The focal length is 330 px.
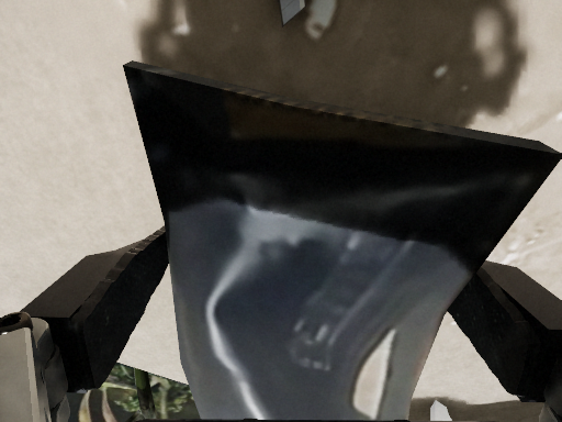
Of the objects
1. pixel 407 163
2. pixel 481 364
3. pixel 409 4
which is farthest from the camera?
pixel 481 364

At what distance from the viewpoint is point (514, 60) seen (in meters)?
0.126

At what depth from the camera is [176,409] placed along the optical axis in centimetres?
148.1

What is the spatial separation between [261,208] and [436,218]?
45mm

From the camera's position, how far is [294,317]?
0.385 ft

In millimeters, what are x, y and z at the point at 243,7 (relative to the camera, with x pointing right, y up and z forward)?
(-14, 75, 121)

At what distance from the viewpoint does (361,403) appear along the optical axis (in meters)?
0.150

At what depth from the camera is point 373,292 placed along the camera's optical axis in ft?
0.347

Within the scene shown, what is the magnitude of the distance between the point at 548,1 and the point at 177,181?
0.462ft

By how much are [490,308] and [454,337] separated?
0.534 ft

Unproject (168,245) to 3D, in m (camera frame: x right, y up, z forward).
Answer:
(-0.039, -0.012, 0.113)

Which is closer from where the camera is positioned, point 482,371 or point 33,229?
point 33,229

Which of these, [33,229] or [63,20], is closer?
[63,20]

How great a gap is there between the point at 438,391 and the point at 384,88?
0.788ft

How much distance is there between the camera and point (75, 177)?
0.166 metres

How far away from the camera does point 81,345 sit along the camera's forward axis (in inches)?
2.65

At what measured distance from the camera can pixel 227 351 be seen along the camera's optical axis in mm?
133

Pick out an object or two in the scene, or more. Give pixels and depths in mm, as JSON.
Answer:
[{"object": "glossy black sculpted panel", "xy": [288, 233], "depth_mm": 97}]
